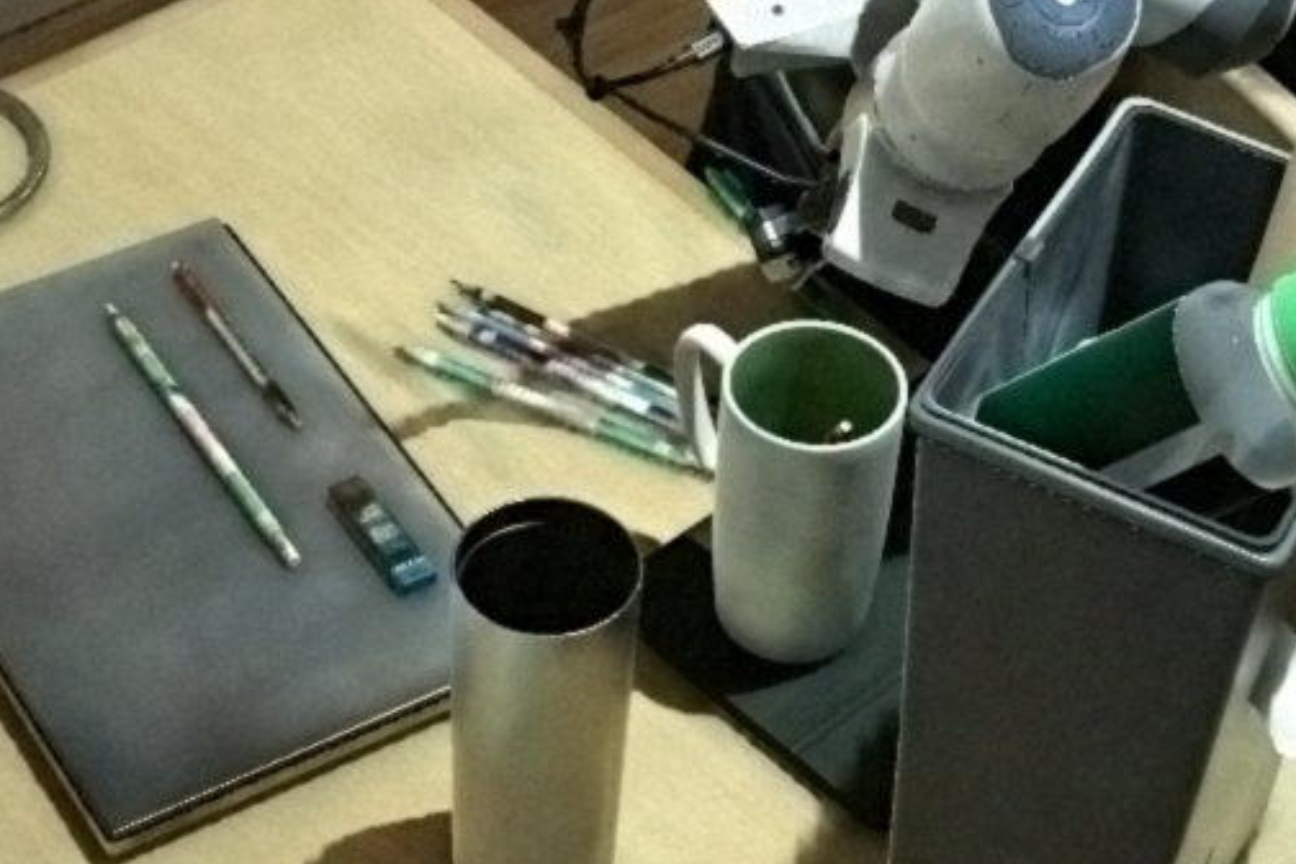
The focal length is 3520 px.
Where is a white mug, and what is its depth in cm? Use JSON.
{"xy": [813, 556], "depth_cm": 161.2}
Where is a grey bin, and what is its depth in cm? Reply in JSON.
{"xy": [1065, 597], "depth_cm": 132.9}
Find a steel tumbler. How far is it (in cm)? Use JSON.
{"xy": [518, 811], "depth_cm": 150.6}
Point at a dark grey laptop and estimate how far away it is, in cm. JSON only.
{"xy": [204, 636], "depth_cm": 163.7}
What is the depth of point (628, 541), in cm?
148.1
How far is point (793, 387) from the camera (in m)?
1.652
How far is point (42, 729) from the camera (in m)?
1.589
